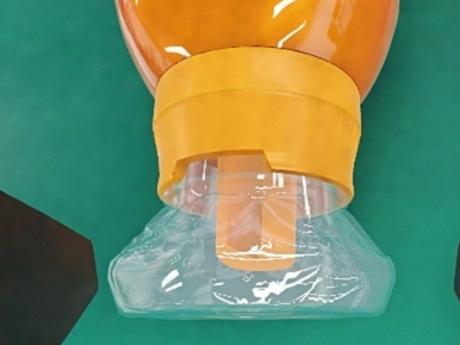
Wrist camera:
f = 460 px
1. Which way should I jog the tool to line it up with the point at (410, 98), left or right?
right
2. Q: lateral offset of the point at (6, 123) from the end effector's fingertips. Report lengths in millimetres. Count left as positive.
127
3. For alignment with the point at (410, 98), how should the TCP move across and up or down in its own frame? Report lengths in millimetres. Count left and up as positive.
-43, 21
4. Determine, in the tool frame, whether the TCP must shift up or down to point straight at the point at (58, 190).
down
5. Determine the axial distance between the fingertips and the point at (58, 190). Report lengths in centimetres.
8.8
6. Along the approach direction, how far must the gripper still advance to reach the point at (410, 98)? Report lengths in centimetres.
6.7
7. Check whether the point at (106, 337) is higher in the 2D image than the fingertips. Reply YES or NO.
NO
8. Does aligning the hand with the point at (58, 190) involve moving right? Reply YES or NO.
NO
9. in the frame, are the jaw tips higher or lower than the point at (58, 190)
lower
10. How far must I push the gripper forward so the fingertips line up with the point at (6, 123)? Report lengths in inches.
4.7
